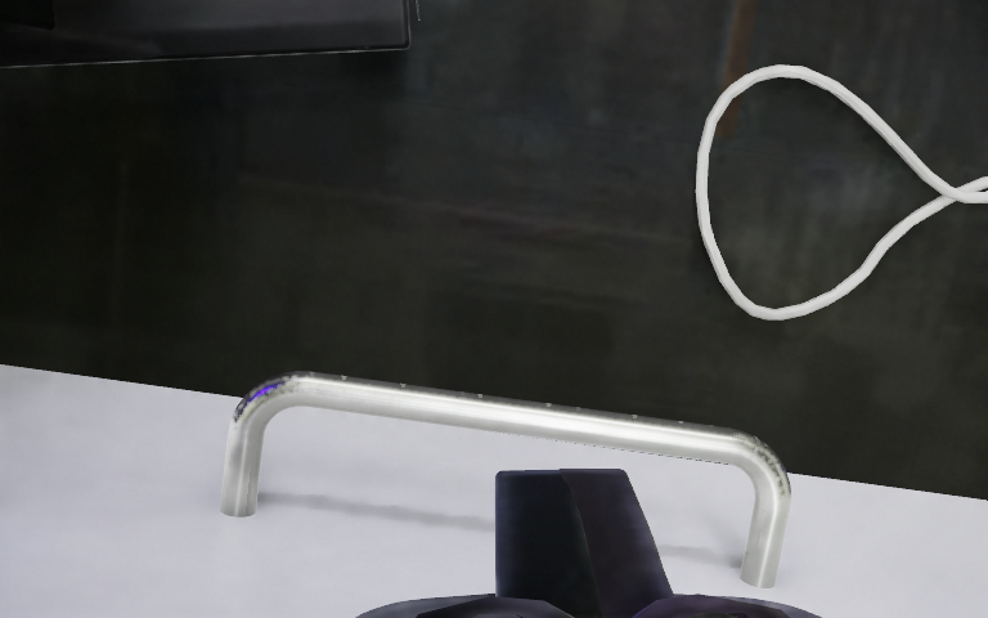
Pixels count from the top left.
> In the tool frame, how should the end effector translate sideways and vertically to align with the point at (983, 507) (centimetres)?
12 centimetres to the right / 5 centimetres down
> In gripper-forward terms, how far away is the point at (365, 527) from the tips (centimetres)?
10 centimetres
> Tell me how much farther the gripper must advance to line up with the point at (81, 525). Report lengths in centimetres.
8 centimetres
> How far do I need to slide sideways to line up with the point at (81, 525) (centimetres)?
8 centimetres to the left
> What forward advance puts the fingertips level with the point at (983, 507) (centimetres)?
17 centimetres
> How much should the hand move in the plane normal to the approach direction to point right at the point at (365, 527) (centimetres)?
3 centimetres to the left / 3 centimetres down
